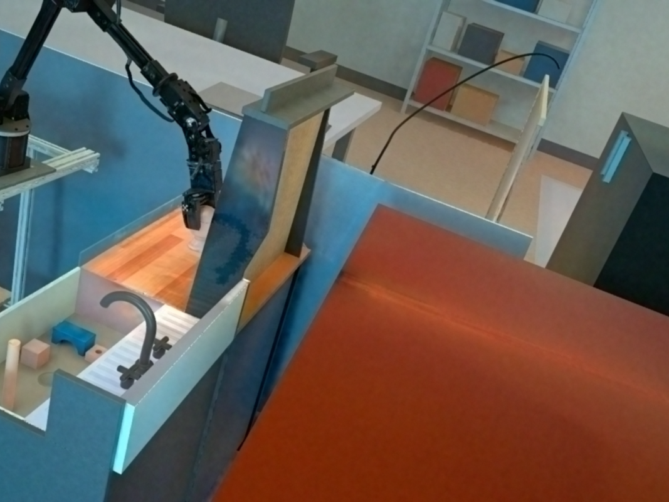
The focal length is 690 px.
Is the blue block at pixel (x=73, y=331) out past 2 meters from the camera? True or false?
False
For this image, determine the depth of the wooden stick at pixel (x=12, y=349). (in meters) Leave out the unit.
0.91
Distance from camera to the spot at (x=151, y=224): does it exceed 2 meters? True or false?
False
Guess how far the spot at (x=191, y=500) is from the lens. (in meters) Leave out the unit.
1.34
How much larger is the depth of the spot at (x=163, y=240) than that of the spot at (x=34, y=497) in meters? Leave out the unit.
0.46
